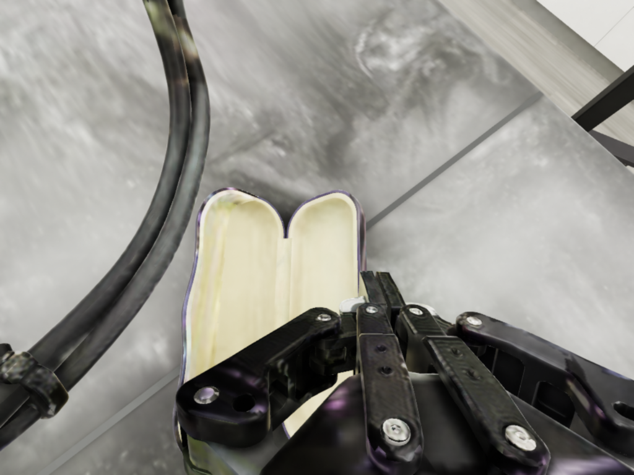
| point (3, 198) sideways correction (millimetres) | left by 261 |
| point (299, 166) left/right of gripper | left |
| claw tip to point (364, 174) distance (millimetres) | 113 |
